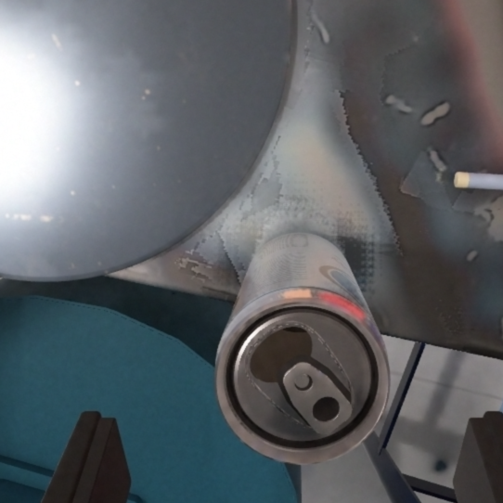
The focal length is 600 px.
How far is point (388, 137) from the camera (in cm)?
29.1
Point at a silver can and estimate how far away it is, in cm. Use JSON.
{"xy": [326, 332], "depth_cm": 17.4}
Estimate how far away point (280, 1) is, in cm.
27.5
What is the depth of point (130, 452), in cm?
62.7
